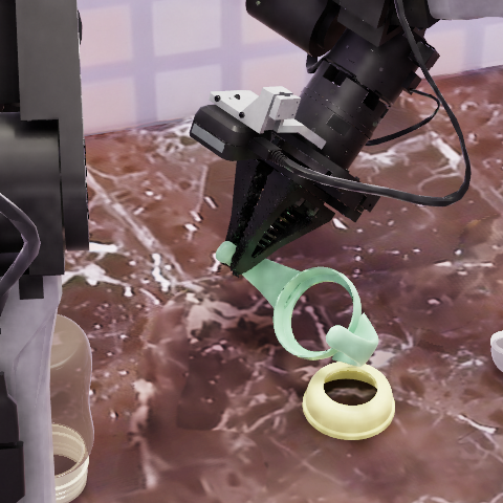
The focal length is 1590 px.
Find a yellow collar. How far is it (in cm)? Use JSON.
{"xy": [316, 412], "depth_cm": 109.0}
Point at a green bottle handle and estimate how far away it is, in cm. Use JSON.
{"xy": [270, 278], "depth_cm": 113.1}
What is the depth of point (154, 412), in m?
1.098
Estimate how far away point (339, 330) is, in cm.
102.5
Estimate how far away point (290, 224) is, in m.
1.118
